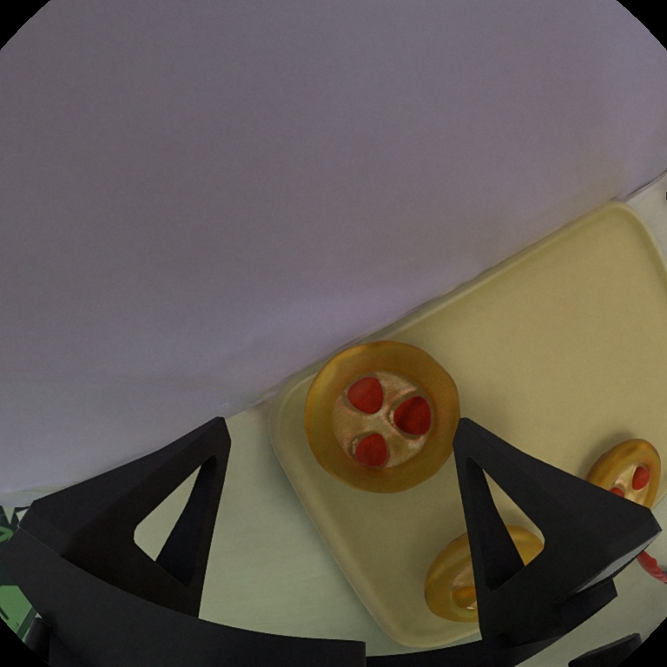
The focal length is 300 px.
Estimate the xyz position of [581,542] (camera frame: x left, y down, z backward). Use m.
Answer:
(-0.046, 0.039, -0.033)

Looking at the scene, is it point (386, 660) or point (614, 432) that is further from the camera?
point (614, 432)

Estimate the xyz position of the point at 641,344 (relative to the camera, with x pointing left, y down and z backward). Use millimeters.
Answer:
(-207, 7, -127)

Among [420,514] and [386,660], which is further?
[420,514]

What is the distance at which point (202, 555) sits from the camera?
0.07 meters

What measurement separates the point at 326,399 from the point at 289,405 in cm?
3.3

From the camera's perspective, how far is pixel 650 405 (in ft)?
0.40

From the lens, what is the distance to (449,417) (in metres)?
0.12

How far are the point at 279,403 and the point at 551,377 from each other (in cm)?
15.3

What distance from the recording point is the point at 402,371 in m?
0.13

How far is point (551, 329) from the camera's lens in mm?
141

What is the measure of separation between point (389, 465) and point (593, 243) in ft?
0.62

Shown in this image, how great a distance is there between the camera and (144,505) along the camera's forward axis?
5.4 cm

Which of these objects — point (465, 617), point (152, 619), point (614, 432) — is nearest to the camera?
point (152, 619)

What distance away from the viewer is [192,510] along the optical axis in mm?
82

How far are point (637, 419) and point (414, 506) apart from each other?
0.541 ft

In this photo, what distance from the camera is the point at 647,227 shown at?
12.1 centimetres
